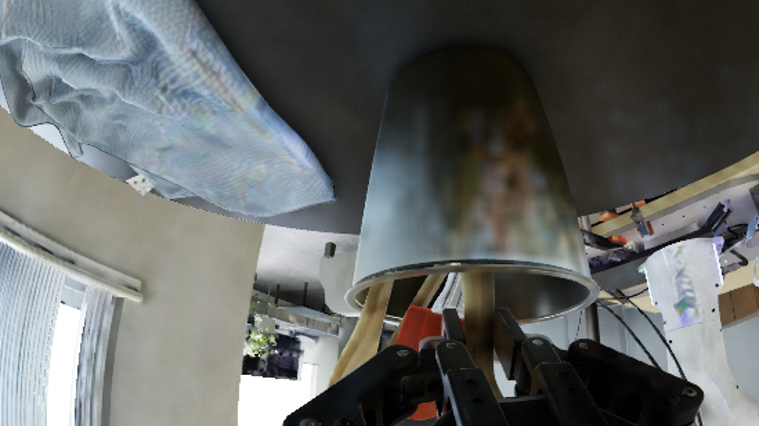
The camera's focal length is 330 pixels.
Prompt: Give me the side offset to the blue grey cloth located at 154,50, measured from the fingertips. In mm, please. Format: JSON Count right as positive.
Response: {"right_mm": -224}

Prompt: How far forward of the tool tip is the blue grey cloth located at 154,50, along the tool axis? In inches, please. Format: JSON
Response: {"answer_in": 1.1}

